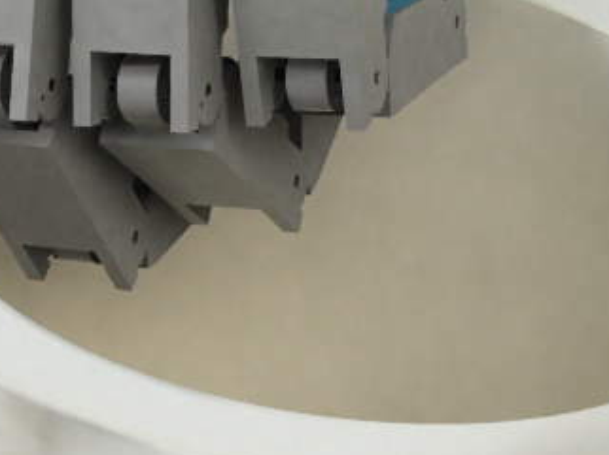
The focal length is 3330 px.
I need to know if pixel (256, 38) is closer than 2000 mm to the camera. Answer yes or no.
Yes
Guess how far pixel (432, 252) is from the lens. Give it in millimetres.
Approx. 805 mm
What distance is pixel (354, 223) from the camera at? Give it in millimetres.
Approx. 807 mm
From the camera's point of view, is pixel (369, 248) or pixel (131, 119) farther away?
Pixel (369, 248)
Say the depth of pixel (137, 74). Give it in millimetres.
Approx. 692 mm
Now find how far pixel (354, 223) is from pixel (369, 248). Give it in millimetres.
Approx. 7 mm
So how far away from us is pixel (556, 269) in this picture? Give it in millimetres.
Approx. 791 mm
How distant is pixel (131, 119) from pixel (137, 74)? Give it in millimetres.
Approx. 11 mm
